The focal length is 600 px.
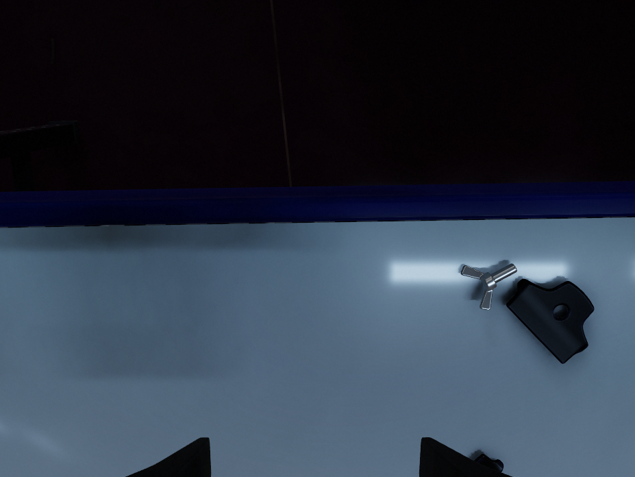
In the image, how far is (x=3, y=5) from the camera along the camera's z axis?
38.78 inches

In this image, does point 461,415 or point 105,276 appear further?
point 461,415

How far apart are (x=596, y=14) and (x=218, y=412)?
0.98 meters

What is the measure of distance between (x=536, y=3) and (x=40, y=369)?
96.9cm

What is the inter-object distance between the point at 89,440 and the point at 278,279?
13.5 cm

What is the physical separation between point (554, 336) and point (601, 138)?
2.864 ft

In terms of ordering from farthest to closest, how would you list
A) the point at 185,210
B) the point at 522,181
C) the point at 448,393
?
the point at 522,181 > the point at 448,393 > the point at 185,210

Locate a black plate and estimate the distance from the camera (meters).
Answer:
(579, 307), 0.295 meters

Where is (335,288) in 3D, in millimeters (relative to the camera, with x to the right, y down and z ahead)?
(9, 25, 297)

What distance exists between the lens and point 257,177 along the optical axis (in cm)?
106.0

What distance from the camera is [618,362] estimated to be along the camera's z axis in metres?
0.31

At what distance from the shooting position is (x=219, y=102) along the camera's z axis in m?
1.03

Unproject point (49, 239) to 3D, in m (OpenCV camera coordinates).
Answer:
(-0.129, 0.001, 0.288)

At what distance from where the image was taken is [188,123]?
1036mm

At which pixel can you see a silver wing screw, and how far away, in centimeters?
[486,304], 29.1 centimeters

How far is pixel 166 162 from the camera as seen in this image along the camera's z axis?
1.05 meters

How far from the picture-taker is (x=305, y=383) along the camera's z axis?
1.013 feet

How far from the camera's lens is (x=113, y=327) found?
30.0cm

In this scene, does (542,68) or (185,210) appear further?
(542,68)
